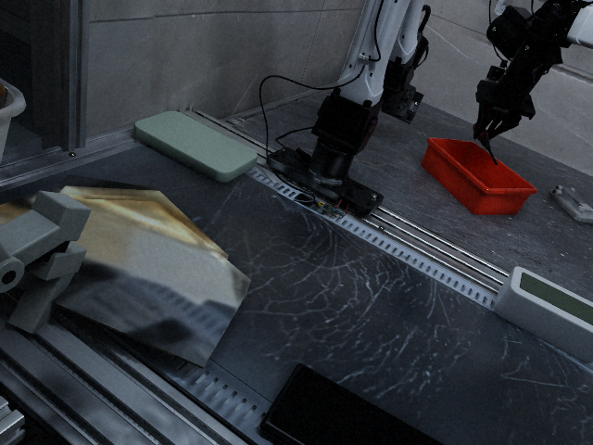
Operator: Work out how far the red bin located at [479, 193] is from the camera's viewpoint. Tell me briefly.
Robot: It's about 34.3 in away.
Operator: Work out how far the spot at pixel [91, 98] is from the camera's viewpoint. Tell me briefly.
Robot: It's about 28.2 in away.
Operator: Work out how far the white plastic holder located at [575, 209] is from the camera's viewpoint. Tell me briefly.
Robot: It's about 40.0 in away.
